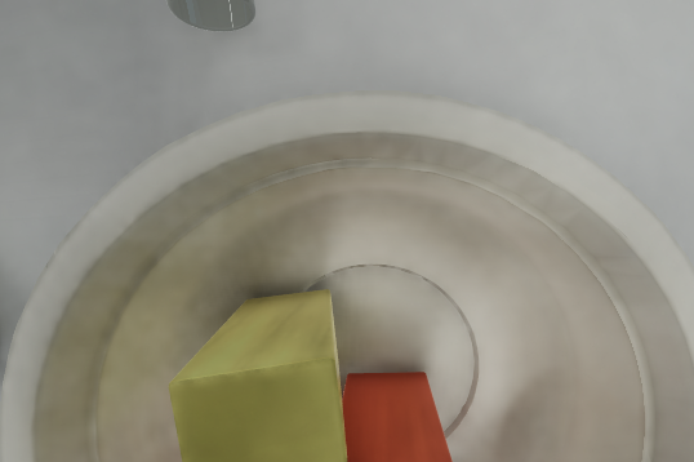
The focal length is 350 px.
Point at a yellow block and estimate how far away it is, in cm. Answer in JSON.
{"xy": [227, 404], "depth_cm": 6.1}
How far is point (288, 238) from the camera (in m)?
0.11
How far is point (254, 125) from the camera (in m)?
0.06
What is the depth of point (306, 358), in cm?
6.4
